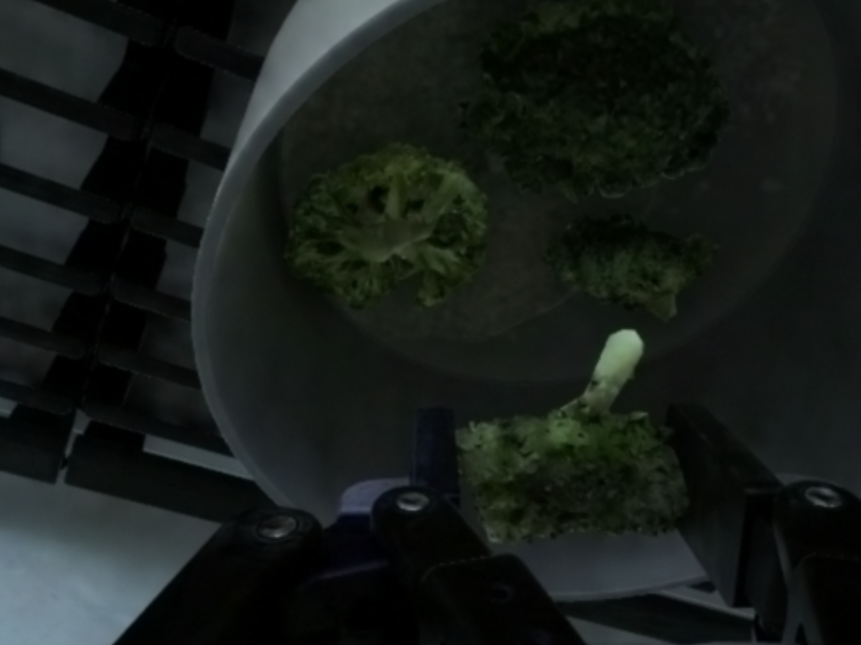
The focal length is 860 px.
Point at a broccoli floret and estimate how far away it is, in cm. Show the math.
Position in the image: (601, 271)
Edge pixels: (551, 239), (692, 281)
Size in pixels = √((692 - 551)² + (281 - 239)²) = 147 px
Real size ≈ 5.0 cm
Depth = focal length · real size / size in pixels = 860 · 5.0 / 147 = 29.3 cm
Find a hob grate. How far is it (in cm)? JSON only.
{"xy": [222, 497], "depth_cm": 41.2}
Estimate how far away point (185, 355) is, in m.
0.44
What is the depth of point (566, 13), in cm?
22.2
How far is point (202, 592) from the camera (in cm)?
10.2
